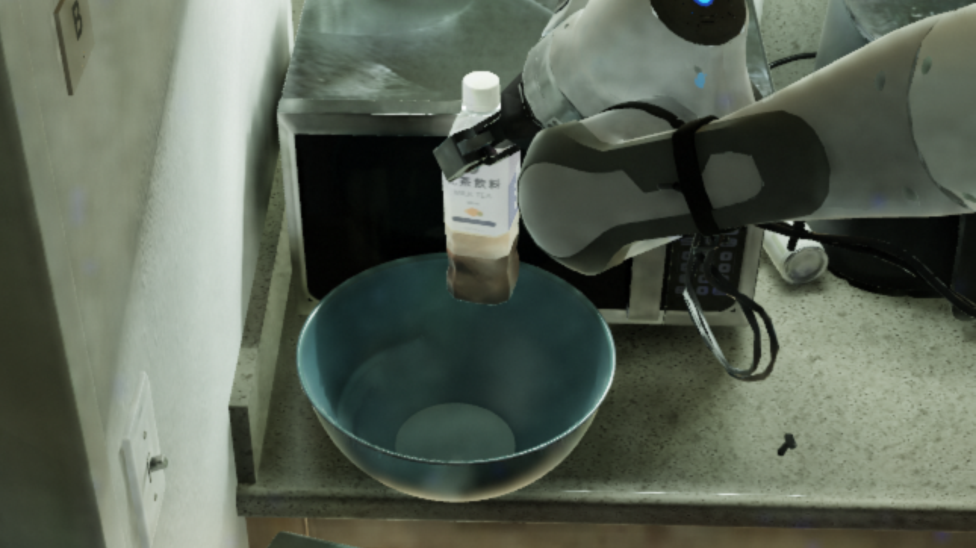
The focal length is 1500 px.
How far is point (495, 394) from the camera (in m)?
1.513
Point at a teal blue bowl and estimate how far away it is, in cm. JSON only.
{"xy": [451, 379], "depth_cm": 152.6}
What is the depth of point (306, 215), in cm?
150.5
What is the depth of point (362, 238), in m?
1.517
